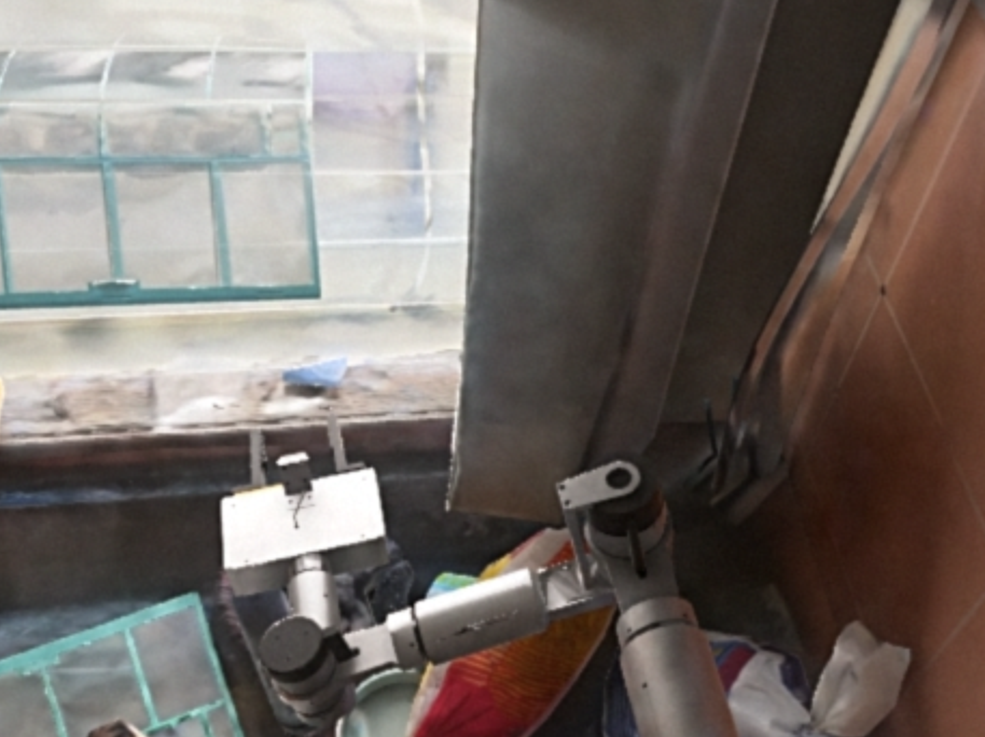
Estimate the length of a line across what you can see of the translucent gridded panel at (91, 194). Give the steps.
Real span ≈ 21.6 cm
Opposite edges: (87, 52), (95, 305)
Span in the image = √((95 - 87)² + (305 - 52)²) = 253 px
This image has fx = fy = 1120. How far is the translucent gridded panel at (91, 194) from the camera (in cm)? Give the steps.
Depth = focal length · real span / span in the image = 1120 · 21.6 / 253 = 95.6 cm
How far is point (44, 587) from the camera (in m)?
1.185
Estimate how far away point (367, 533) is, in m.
1.027
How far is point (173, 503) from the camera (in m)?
1.206
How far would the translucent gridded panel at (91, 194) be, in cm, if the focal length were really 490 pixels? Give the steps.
Depth = focal length · real span / span in the image = 490 · 21.6 / 253 = 41.8 cm
